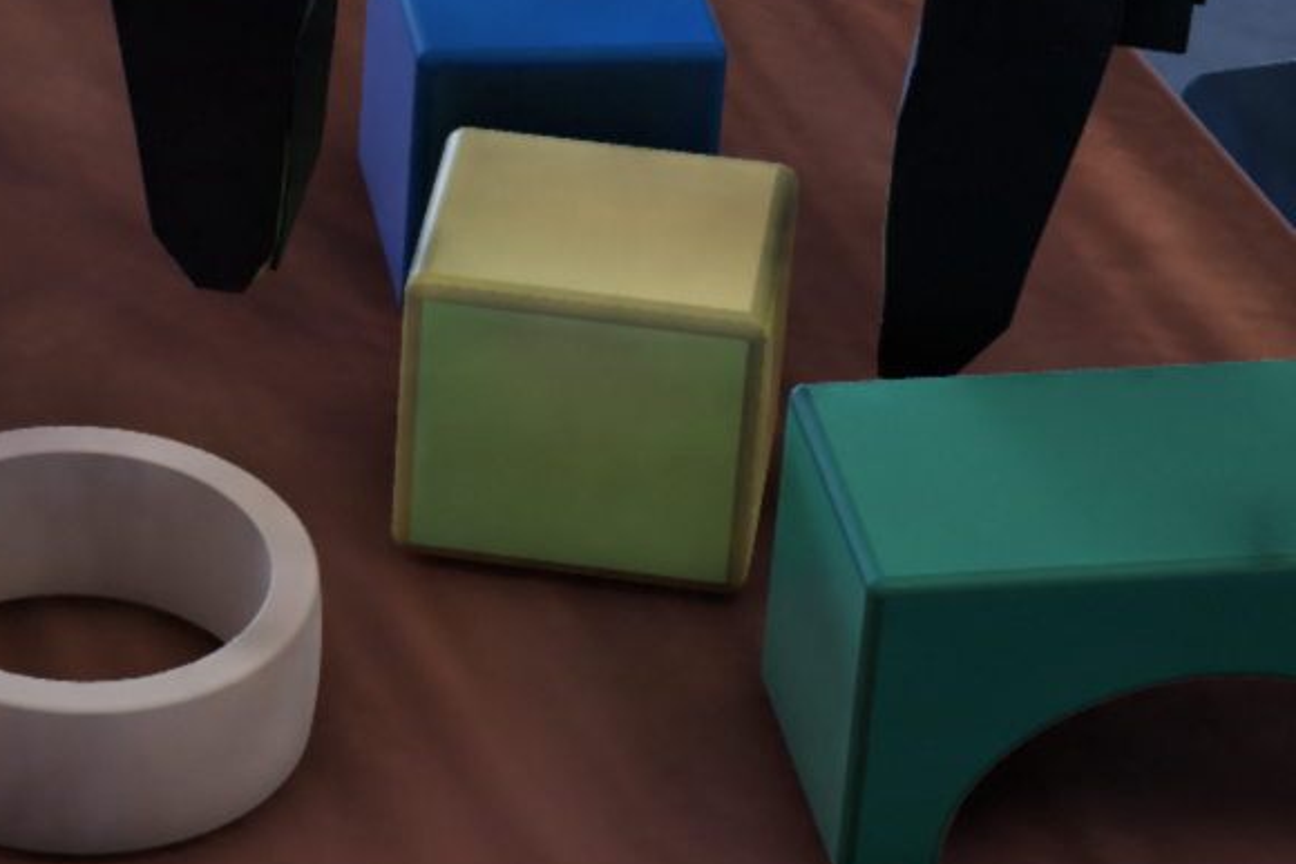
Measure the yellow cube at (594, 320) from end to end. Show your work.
Real span ≈ 3.8 cm
Edge pixels: (565, 571), (615, 145)
Span in pixels = √((615 − 565)² + (571 − 145)²) = 429 px
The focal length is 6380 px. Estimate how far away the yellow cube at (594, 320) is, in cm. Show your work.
Depth = focal length × real span ÷ span in pixels = 6380 × 3.8 ÷ 429 = 56.5 cm
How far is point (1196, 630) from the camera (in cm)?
51.4
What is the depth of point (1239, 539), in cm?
51.4
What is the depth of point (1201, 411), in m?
0.529
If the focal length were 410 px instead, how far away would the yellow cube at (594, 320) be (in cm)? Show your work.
Depth = focal length × real span ÷ span in pixels = 410 × 3.8 ÷ 429 = 3.6 cm
